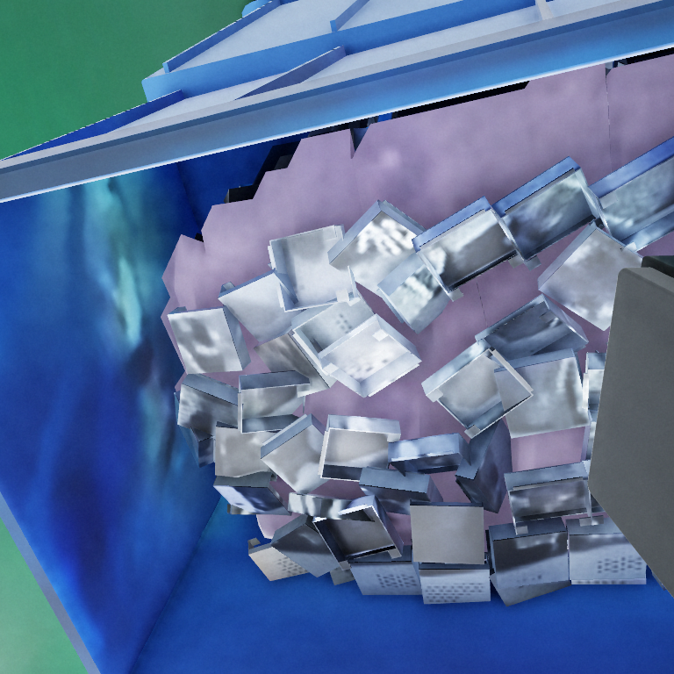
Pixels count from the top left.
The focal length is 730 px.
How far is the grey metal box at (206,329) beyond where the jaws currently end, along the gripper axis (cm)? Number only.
35.0
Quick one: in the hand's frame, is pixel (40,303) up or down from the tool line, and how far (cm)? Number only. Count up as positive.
-9.6
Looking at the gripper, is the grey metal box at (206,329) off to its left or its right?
left
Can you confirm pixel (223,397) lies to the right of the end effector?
no
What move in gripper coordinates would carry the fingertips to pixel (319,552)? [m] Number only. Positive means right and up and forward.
[0.034, -0.265, 0.339]
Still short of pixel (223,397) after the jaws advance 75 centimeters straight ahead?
no
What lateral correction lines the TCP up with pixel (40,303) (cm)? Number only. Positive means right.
-14.1
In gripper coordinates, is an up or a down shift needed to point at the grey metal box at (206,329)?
down
